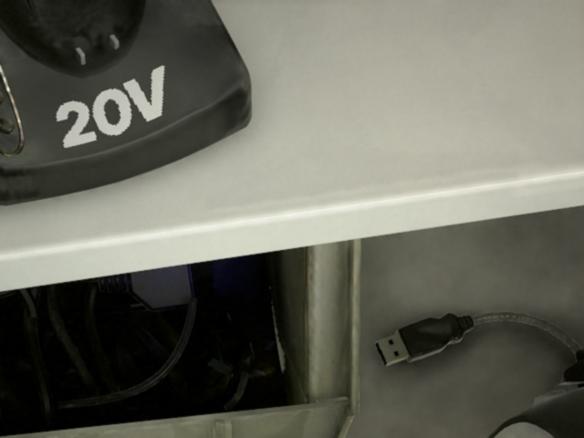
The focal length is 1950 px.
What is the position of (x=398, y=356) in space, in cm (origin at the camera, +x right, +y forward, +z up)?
(4.9, 90.4, -6.4)

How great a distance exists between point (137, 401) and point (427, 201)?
30.9 centimetres

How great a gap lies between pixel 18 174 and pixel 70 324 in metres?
0.32

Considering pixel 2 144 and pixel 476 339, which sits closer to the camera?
pixel 2 144

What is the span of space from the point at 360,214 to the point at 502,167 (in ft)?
0.14

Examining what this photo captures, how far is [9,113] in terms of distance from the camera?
535 millimetres

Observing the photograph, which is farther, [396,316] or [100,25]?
[396,316]

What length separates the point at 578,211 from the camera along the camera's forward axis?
977mm

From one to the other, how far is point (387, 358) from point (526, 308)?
0.08 m

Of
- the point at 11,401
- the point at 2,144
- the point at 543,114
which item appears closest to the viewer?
the point at 2,144

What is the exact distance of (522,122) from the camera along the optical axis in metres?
0.57

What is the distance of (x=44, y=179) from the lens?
539 millimetres

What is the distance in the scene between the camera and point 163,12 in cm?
54.7

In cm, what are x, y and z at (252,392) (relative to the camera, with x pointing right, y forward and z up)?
(-1.7, 84.0, -7.5)

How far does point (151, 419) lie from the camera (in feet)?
2.66

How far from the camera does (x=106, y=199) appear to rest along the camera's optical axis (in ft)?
1.80

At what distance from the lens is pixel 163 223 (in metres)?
0.54
